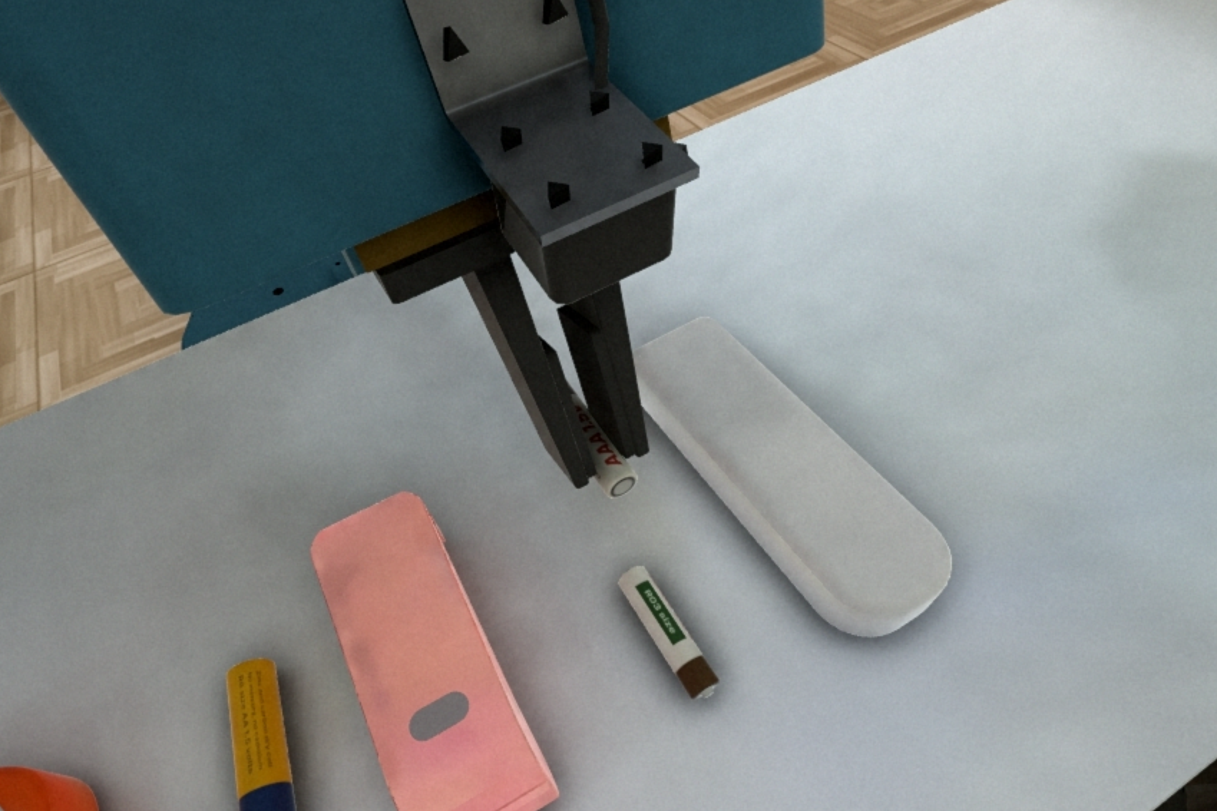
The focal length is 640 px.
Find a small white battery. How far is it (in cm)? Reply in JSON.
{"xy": [700, 675], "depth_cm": 18.5}
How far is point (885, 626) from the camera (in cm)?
18.7
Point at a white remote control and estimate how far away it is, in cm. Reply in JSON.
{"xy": [734, 430], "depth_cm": 21.9}
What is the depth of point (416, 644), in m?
0.172
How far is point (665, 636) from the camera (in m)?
0.193
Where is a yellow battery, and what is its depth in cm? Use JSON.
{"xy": [270, 805], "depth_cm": 17.5}
